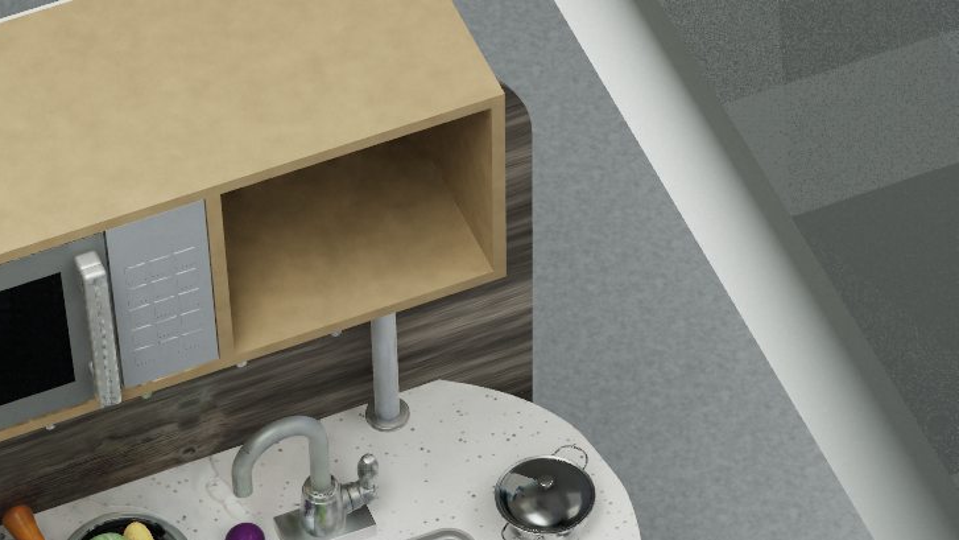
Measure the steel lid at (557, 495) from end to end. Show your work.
True size ≈ 9.0 cm
Opposite edges: (499, 495), (591, 495)
Apparent size = 591 - 499 = 92 px
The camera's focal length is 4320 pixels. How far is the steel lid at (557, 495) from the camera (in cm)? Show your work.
Depth = focal length * true size / apparent size = 4320 * 9.0 / 92 = 422.6 cm
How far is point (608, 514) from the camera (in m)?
4.26
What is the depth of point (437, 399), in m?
4.35
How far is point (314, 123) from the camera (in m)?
3.66
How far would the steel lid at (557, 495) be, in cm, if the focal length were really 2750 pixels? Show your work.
Depth = focal length * true size / apparent size = 2750 * 9.0 / 92 = 269.0 cm
